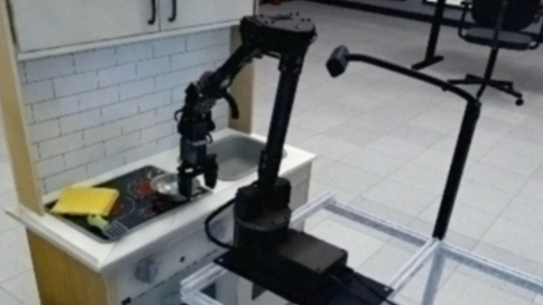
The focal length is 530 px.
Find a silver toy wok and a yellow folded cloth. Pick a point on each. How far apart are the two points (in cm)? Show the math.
Silver toy wok: pixel (161, 187), depth ~ 109.6 cm
Yellow folded cloth: pixel (76, 198), depth ~ 103.0 cm
Gap in the image plane ~ 15.2 cm
Depth gap = 109.6 - 103.0 = 6.6 cm
Total distance = sqrt(gap in the image plane**2 + depth gap**2) = sqrt(15.2**2 + 6.6**2) = 16.6 cm
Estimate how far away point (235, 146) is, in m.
1.398
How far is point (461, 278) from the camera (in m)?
2.119
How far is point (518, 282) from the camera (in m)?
0.995
